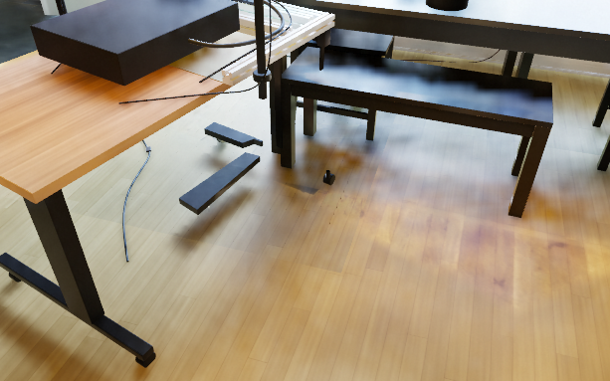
[INFO] estimated 3D distance, the cable at pixel x=123, y=229 to the bench at pixel x=497, y=105: 1.49 meters.
[INFO] the bench at pixel x=497, y=105 depth value: 1.94 meters.
[INFO] shallower of the spot at pixel x=461, y=1 and the spot at pixel x=394, y=185: The spot at pixel x=461, y=1.
[INFO] distance camera to the cable at pixel x=123, y=229: 2.02 meters.
[INFO] the spot at pixel x=382, y=262 distance from lens: 1.90 meters.
[INFO] the spot at pixel x=212, y=177/the spot at pixel x=135, y=280 farther from lens: The spot at pixel x=212, y=177.
